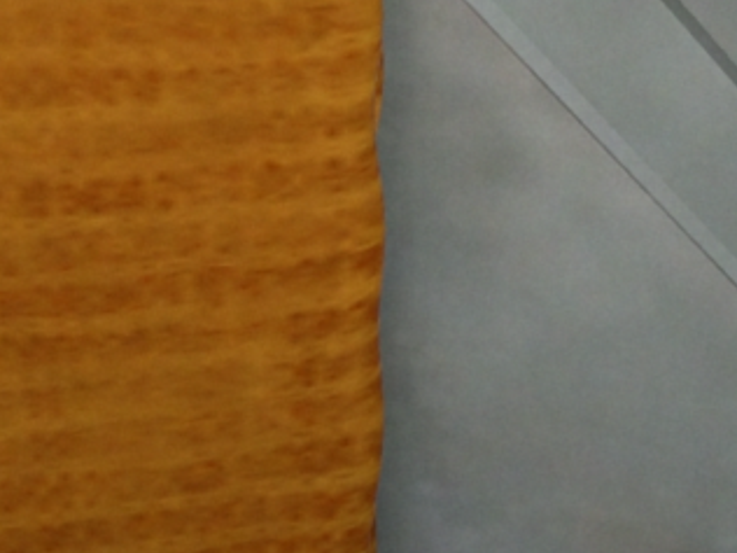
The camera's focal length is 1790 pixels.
### Let me check the distance from point (96, 246) to point (591, 82). In mm, please.
36 millimeters

### Let me check the distance from point (75, 80) to point (418, 192). In mm, please.
24 millimeters

### Let me check the distance from point (187, 425) to point (351, 40). In mm, please.
25 millimeters

### Find the depth of point (351, 40). In mm, please.
87 millimeters

### Guess how far point (418, 192) is from the lens. In mm, please.
103 millimeters

### So how far away from us is point (75, 80) in this picture? In mm, please.
87 millimeters

### i need the depth for point (591, 82)
In mm, please.
113 millimeters

